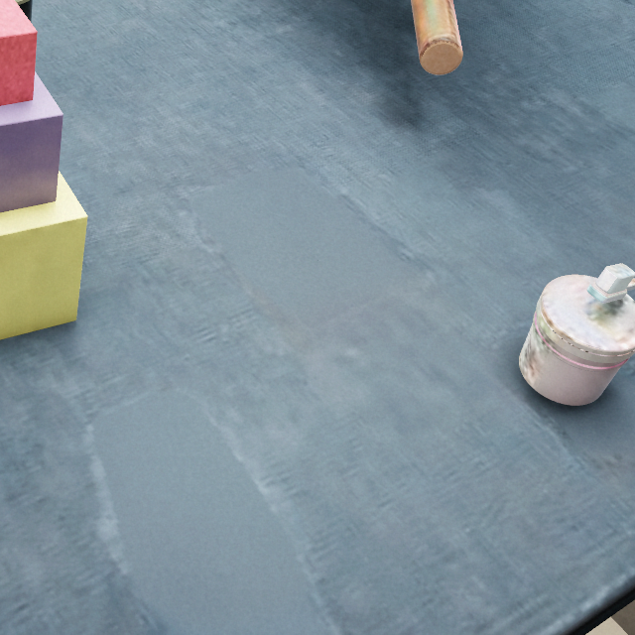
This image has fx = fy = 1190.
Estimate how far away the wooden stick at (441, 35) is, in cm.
72.0
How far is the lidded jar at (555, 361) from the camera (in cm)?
58.9
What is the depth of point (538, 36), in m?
0.870
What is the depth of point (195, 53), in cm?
78.3
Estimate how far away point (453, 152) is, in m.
0.751
